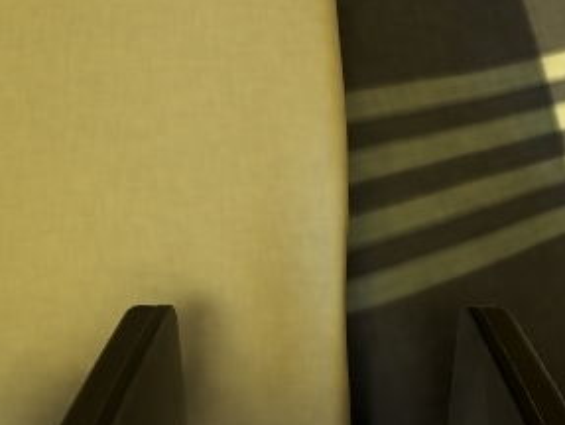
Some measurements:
How far is the surface at (327, 376) from me, looking through this camera?
(1) 170 mm (2) 111 mm
(2)
how far away is the surface at (353, 8) from the camera in this shot
(1) 250 mm (2) 1096 mm (3) 523 mm (4) 119 mm
(4)
So how far away from us is the surface at (483, 209) in this picture?
(1) 204 mm (2) 124 mm
(2)
How far back from the lens is the surface at (113, 117)?
(1) 107 mm (2) 193 mm
(1)
i need the depth for the surface at (402, 274)
(1) 171 mm (2) 255 mm (3) 114 mm
(3)
Distance of the surface at (272, 313) from the lens?
(1) 51 mm (2) 240 mm (3) 110 mm
(3)
Can you measure the surface at (327, 376) to the surface at (353, 8)?
(1) 73 mm (2) 147 mm (3) 295 mm (4) 591 mm
(1)
